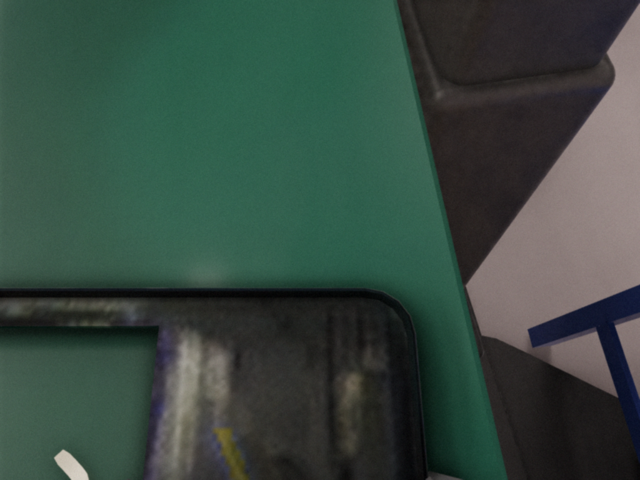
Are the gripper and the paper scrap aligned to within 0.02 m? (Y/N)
N
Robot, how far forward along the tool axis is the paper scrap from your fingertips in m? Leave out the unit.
0.007
